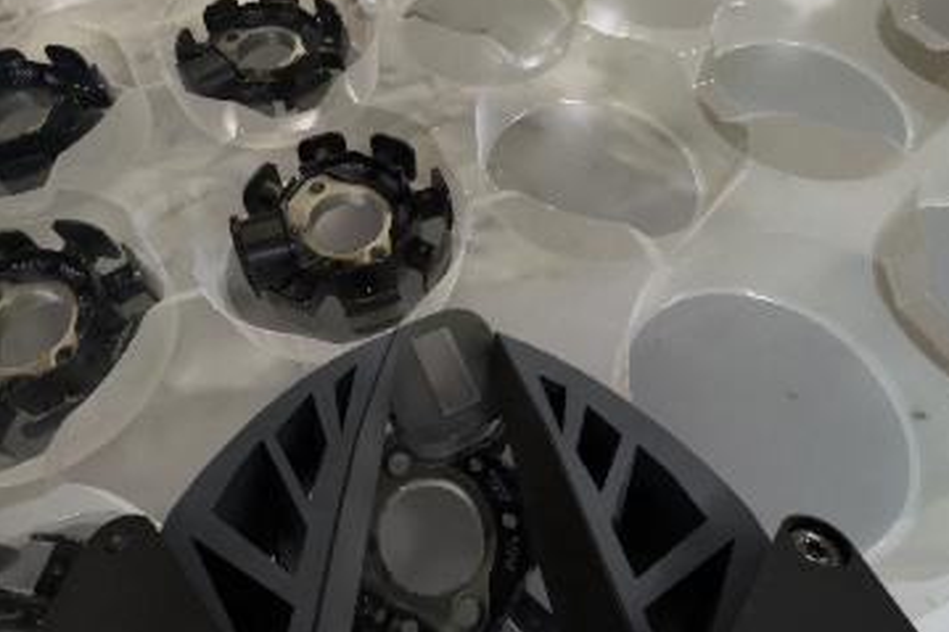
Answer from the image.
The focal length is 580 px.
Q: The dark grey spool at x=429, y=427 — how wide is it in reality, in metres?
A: ~0.02 metres.
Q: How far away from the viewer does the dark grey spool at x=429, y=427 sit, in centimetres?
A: ~12 centimetres.
